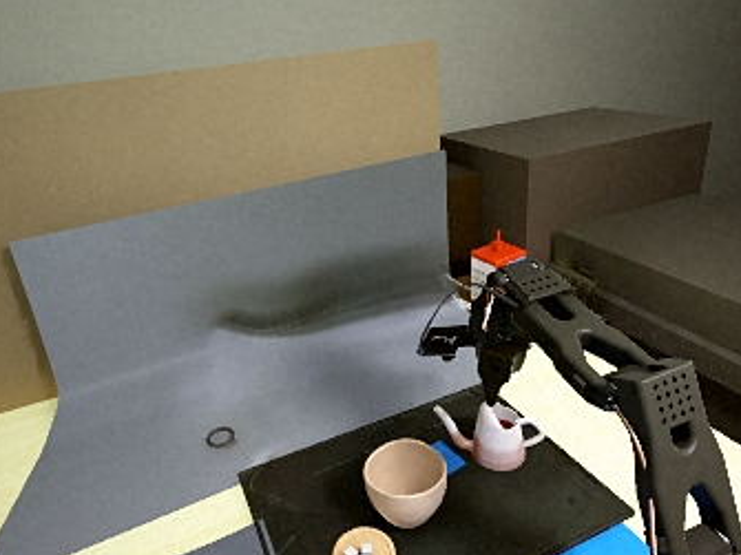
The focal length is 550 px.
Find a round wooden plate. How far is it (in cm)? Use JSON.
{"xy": [383, 551], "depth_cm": 54.4}
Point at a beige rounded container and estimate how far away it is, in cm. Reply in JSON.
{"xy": [419, 489], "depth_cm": 59.4}
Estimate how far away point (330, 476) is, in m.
0.65
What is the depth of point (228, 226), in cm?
85.2
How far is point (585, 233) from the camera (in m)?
0.94
